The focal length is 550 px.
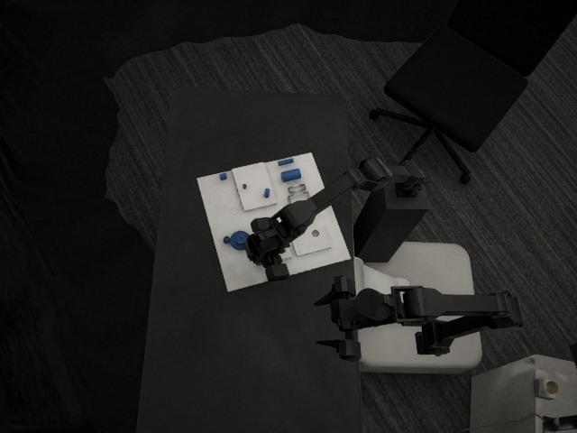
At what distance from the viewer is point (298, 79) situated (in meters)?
2.85

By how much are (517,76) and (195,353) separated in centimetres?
182.3

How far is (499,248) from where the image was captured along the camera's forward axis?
2.56 metres

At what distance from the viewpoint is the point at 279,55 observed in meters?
2.91

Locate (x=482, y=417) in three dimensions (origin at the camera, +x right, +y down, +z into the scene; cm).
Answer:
(74.4, 76.8, 209.5)

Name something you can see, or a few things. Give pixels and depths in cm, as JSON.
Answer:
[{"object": "office chair", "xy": [483, 36], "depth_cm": 240.0}]

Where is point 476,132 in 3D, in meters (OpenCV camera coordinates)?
(0.771, -0.346, 2.244)

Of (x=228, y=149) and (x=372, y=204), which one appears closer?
(x=228, y=149)

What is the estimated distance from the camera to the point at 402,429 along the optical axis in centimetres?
218.8

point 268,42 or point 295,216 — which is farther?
point 268,42

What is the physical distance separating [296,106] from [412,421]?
1.33 metres

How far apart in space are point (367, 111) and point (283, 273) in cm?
154.6

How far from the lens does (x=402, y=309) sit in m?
1.18

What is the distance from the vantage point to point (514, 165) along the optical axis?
275.9cm

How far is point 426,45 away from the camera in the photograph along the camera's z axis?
2412mm

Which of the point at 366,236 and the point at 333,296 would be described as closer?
the point at 333,296

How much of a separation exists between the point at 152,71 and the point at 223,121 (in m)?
1.15

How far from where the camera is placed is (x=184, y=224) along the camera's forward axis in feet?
5.46
